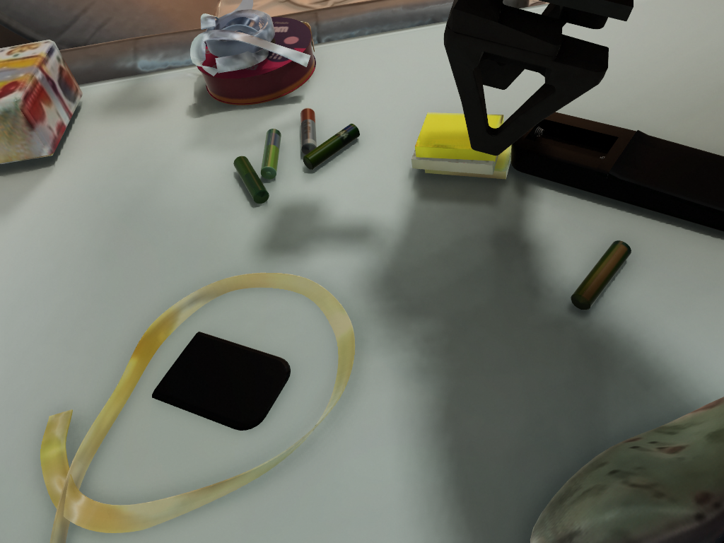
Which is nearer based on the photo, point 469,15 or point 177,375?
point 469,15

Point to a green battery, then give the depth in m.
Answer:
[343,138], 0.430 m

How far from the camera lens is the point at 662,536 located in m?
0.187

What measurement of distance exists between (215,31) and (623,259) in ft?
1.051

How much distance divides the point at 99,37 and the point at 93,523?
1029 mm

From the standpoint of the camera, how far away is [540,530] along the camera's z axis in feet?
0.723

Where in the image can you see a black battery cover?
(192, 380)

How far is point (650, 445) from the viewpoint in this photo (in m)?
0.232

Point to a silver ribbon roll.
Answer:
[233,44]

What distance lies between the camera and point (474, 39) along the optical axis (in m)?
0.262

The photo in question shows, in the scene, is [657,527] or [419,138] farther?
[419,138]

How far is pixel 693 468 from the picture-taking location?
208mm

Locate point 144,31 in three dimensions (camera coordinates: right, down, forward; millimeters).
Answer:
(-388, -429, 1159)

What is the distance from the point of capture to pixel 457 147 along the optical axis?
1.262ft

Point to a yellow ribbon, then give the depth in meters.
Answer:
(61, 476), 0.289 meters

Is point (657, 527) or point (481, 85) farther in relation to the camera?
point (481, 85)

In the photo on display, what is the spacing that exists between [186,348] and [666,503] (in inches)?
9.17

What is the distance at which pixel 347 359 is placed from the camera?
31.3 centimetres

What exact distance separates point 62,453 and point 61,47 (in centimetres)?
97.4

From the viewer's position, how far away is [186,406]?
31.3 cm

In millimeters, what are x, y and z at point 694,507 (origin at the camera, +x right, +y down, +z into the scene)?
(99, 70, 194)
